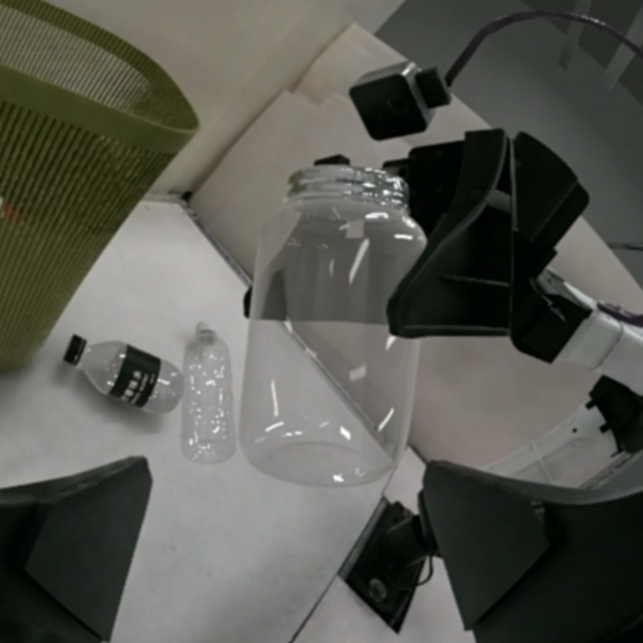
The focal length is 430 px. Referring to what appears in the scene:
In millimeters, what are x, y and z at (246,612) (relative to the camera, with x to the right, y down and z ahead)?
(-69, 298, 369)

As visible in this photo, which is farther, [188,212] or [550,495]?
[188,212]

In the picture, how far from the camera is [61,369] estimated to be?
1.345ft

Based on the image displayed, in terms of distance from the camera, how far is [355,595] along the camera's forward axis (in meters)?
0.48

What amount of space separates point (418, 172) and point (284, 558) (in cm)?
43.5

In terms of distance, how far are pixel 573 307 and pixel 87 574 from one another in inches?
13.52

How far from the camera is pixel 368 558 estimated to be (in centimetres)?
51.1

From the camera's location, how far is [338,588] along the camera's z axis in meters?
0.47

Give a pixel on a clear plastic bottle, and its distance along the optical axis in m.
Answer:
(208, 414), 0.451 m

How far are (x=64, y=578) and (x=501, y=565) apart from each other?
0.10 m

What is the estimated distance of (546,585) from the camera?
0.07 m

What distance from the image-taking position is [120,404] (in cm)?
44.3

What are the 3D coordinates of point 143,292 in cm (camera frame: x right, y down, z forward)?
(-26.2, -4.1, 60.1)

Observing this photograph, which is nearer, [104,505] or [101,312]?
[104,505]

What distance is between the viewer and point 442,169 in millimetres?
217

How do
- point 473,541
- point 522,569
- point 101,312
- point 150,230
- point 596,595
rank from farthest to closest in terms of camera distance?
1. point 150,230
2. point 101,312
3. point 473,541
4. point 522,569
5. point 596,595

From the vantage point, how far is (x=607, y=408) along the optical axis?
1.422 feet

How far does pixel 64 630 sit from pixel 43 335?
35.9 cm
